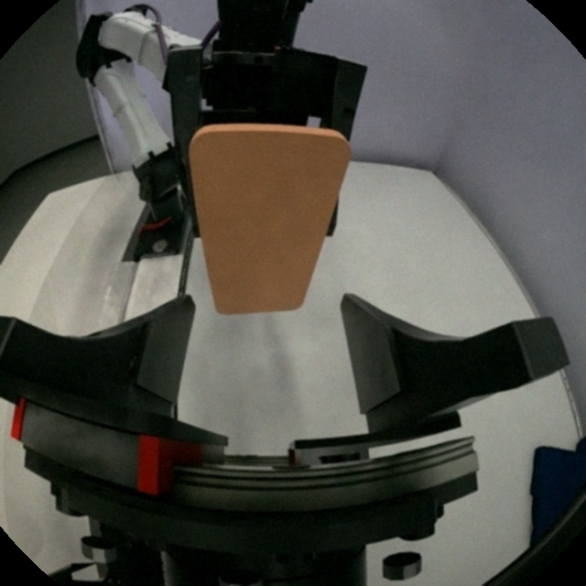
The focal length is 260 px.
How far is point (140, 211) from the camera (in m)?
0.49
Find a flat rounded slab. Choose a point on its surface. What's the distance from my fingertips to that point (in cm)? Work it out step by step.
Where the fingertips would meet: at (266, 290), depth ≈ 14.2 cm
Flat rounded slab: at (297, 173), depth ≈ 11.6 cm
Forward = object depth − fingertip depth = 11.6 − 14.2 = -2.6 cm
Right of the fingertips ≈ 1.7 cm
Down from the fingertips ≈ -5.7 cm
Distance = √(forward² + right² + down²) = √((-2.6)² + 1.7² + (-5.7)²) = 6.5 cm
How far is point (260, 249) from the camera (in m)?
0.16
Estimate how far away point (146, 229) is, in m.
0.43
